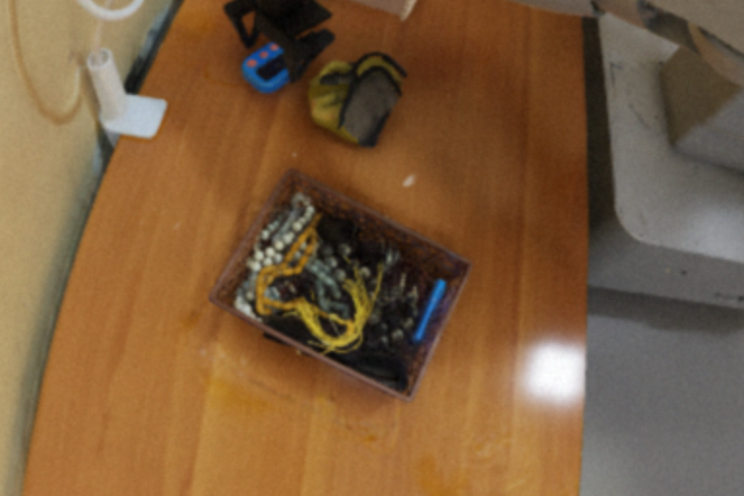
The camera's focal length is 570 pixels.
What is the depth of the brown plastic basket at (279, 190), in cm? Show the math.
True size ≈ 21.5 cm
Edges: (246, 232), (441, 334)
Size in pixels = √((441 − 246)² + (334 − 232)²) = 220 px
Depth = focal length × true size / size in pixels = 570 × 21.5 / 220 = 55.7 cm
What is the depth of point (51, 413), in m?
0.475
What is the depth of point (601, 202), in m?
0.791
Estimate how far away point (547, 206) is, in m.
0.704
